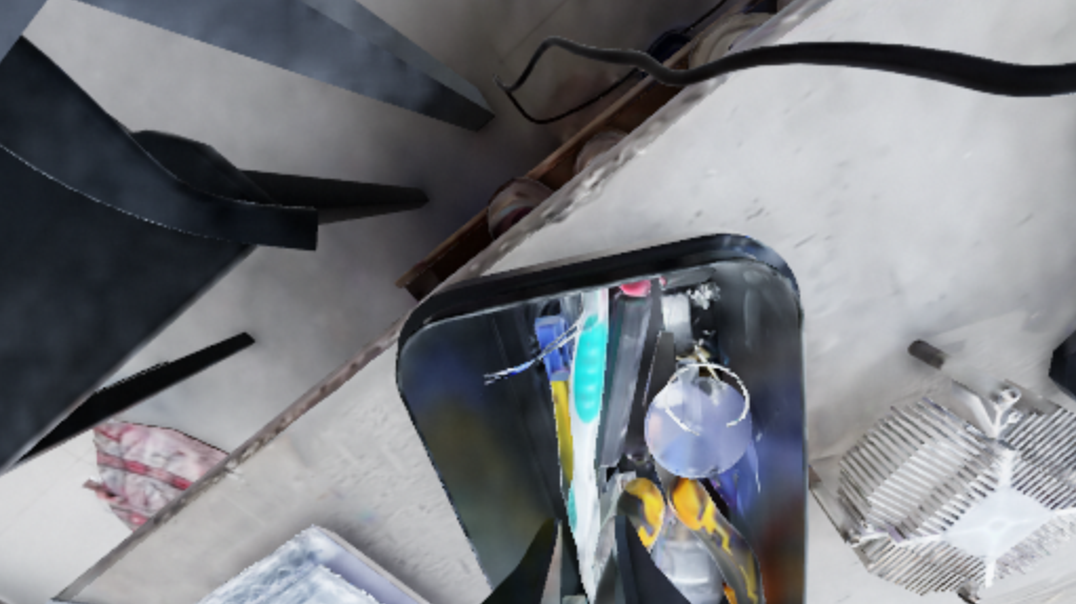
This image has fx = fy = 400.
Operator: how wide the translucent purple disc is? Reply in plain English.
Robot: To grasp the translucent purple disc, the gripper must open about 1.5 inches.
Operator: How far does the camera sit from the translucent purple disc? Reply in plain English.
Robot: The depth of the translucent purple disc is 5.8 inches.
